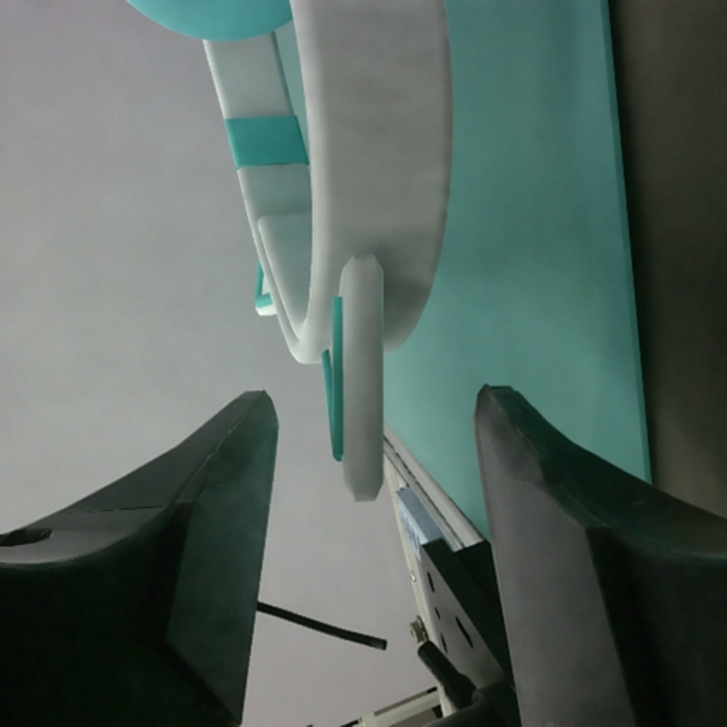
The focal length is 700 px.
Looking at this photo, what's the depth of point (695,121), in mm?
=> 116 millimeters.
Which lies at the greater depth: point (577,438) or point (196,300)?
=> Point (196,300).
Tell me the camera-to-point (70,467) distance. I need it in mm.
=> 471 millimeters.
